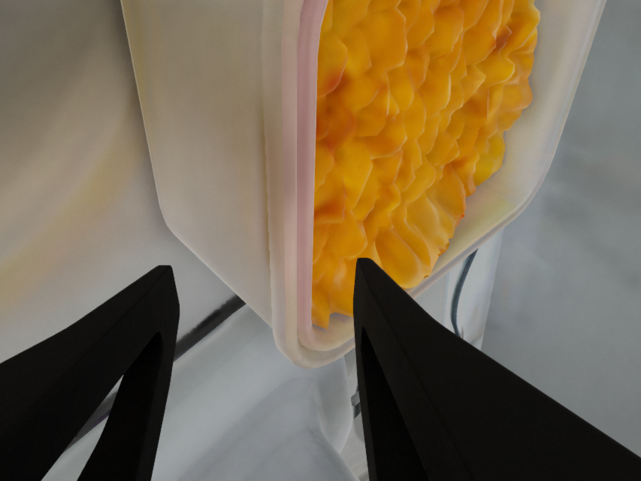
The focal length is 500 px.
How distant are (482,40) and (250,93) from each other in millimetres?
132

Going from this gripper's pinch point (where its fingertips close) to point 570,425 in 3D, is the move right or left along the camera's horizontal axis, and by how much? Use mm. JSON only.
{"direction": "right", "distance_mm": 37}

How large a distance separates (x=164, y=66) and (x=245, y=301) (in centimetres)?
9.1

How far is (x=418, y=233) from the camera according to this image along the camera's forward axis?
9.31 inches

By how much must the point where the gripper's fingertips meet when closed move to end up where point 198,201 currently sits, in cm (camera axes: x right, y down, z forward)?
(-3.4, -2.5, 7.8)

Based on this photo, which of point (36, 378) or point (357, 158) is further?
point (357, 158)

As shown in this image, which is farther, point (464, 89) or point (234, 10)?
point (464, 89)

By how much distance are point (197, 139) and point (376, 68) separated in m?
0.07

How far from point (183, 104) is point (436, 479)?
0.15 meters

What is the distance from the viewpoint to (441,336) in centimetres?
6.8

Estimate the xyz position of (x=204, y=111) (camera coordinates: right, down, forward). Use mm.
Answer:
(-37, -41, 158)

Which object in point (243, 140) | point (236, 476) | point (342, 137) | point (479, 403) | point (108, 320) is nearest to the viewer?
point (479, 403)

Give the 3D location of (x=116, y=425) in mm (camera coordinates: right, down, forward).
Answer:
(-38, 34, 91)

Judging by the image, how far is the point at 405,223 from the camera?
232 millimetres

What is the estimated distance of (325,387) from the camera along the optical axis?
1.152ft

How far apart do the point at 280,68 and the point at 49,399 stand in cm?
8.6

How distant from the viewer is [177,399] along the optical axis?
0.26m

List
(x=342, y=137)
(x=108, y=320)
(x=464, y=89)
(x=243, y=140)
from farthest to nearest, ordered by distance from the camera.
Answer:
(x=464, y=89), (x=342, y=137), (x=243, y=140), (x=108, y=320)

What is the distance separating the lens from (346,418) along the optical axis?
40.6 centimetres

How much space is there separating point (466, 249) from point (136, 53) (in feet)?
0.59

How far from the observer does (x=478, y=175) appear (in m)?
0.29

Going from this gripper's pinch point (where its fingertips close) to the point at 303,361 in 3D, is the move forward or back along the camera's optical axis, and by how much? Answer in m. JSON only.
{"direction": "forward", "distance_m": 0.071}

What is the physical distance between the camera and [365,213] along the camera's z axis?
199mm

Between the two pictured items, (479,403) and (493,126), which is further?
(493,126)

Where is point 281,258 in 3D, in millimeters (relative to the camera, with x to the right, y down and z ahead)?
(-12, 5, 149)

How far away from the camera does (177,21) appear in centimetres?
14.9

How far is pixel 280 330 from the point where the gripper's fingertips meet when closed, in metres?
0.06
